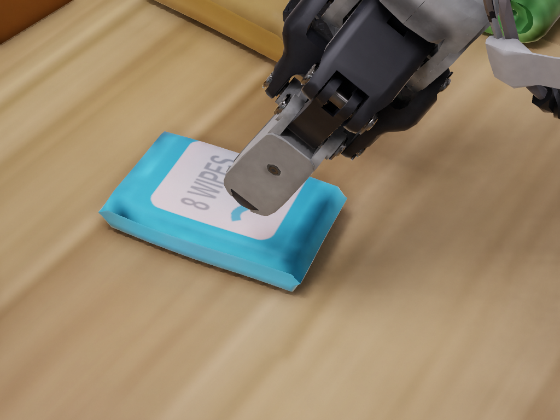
Q: Say the depth of pixel (278, 121). A rough figure will do.
A: 33 cm
Q: Compare the depth of the bright blue wipes packet at (238, 240) and pixel (445, 51); which is closer to the camera?
A: pixel (445, 51)
Q: Camera distance of pixel (366, 81)? A rough figure will do.
A: 31 cm
Q: What's the distance from my viewpoint to pixel (251, 48)? A rough figure will do.
A: 52 cm
Q: is pixel (173, 208) nearer to camera compared to pixel (351, 17)
Write 1 for yes and 0 for no.
A: 0
Q: Find the distance between pixel (555, 112) and the camera. A rough figure will do.
A: 28 cm
Q: If you stretched a string from pixel (555, 112) straight to the bright blue wipes packet at (238, 240), how long would it be? A rough figure will do.
A: 16 cm
